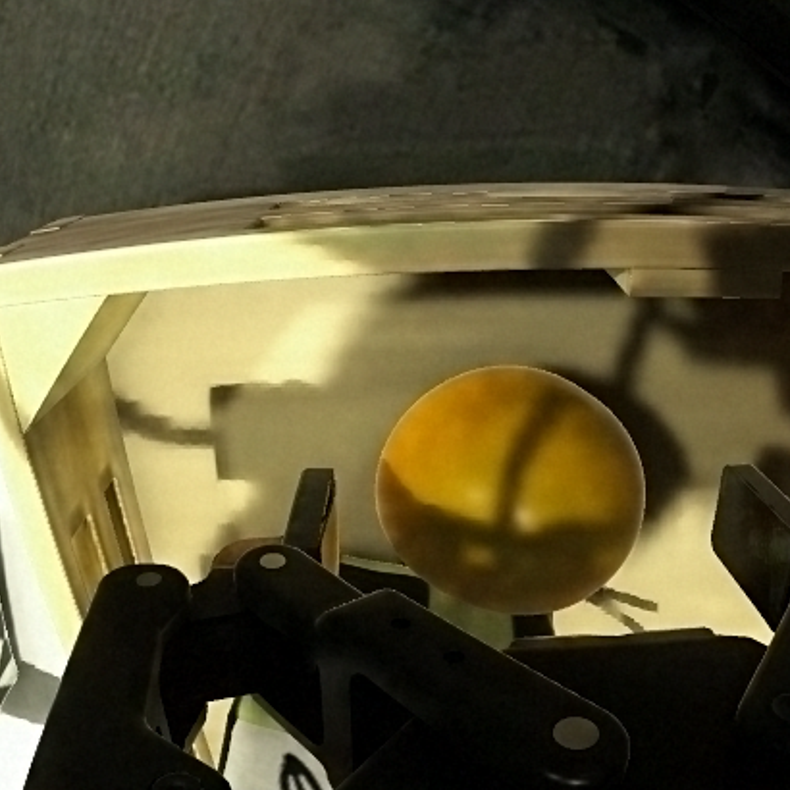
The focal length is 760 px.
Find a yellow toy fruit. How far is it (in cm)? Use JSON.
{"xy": [473, 482], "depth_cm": 15.0}
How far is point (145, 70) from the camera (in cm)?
81.7
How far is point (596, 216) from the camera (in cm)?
12.9
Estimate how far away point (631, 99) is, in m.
0.812
